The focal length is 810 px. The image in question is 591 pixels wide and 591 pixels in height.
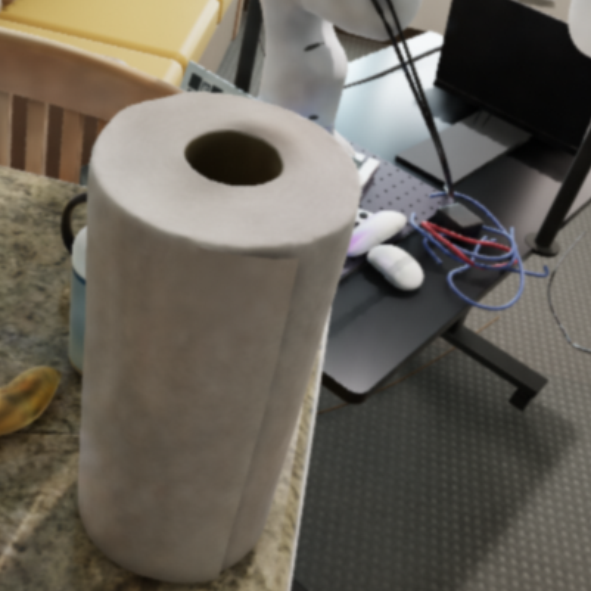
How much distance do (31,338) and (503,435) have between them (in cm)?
163.1

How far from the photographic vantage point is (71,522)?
545 millimetres

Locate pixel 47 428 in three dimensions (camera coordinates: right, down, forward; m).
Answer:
(-0.187, 0.100, 0.600)

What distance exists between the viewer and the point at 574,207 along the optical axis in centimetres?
148.7

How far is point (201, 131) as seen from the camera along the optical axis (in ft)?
1.358

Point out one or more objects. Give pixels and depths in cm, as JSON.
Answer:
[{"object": "white paper towel roll", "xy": [201, 261], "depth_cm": 35.7}]

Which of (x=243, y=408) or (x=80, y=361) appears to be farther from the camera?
(x=80, y=361)

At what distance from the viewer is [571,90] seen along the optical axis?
1560mm

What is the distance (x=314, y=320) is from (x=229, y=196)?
8.0cm

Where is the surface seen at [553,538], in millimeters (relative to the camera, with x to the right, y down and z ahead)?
(583, 552, 1864)

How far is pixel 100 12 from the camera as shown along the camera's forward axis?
2.401 meters

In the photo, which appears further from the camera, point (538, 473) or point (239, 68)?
point (538, 473)

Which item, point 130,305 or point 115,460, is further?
point 115,460

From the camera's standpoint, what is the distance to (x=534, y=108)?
5.367 ft

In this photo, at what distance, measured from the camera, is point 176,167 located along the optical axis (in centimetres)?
38.9

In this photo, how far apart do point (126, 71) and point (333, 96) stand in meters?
0.291

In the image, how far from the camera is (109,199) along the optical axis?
36.2cm

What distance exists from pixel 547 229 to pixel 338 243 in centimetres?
103.2
